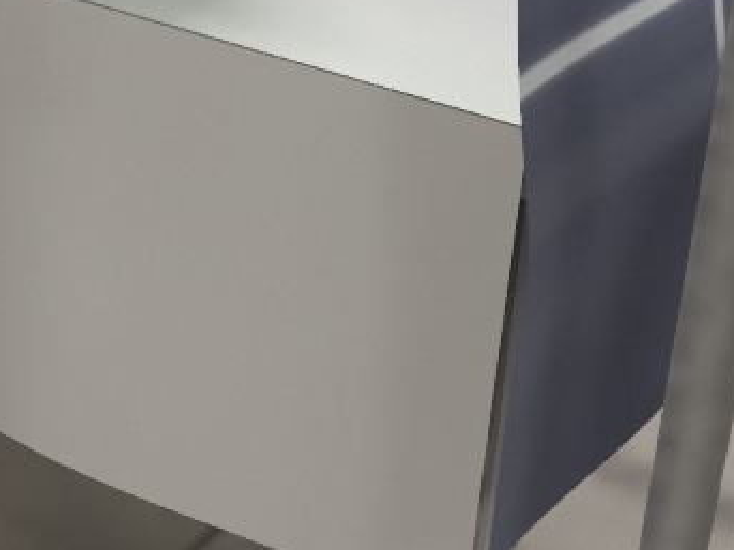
lens-to-point at (332, 182) distance ... 619 mm
lens-to-point at (215, 155) distance ... 639 mm
the point at (1, 319) depth from viewpoint ... 725 mm
range to the point at (18, 58) ... 669 mm
the point at (69, 491) vs the point at (367, 84) closest ... the point at (367, 84)
the point at (324, 238) distance from lens ... 630 mm
dist the point at (1, 319) to the point at (332, 182) ... 180 mm
